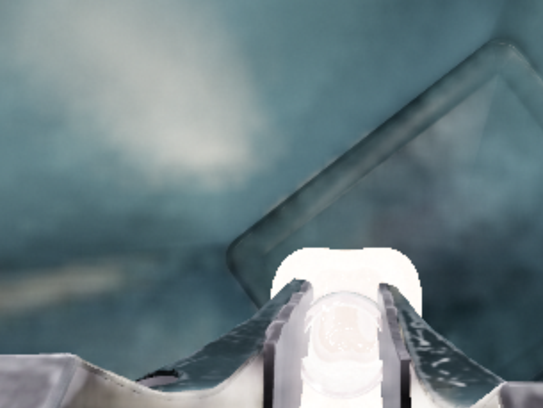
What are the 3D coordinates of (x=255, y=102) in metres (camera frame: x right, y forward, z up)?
(-0.004, 0.206, 0.040)

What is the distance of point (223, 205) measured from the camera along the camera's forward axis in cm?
28.9

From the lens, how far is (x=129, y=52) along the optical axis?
0.140 m

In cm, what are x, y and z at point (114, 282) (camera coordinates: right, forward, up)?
(-7.1, 25.5, -3.8)

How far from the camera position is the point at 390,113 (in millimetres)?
334

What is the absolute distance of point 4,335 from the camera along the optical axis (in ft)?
0.629

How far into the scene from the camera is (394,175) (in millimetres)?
342

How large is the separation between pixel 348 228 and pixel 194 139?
0.174m

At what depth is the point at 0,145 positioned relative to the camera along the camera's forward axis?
5.60 inches

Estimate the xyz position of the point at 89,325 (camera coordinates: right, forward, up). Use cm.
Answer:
(-7.3, 22.7, -5.2)

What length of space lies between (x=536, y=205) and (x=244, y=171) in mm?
200

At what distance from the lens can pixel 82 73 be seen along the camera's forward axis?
0.138m

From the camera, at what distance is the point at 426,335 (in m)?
0.098

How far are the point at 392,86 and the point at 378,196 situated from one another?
85 millimetres

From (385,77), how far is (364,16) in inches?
3.02

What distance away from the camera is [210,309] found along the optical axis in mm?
313
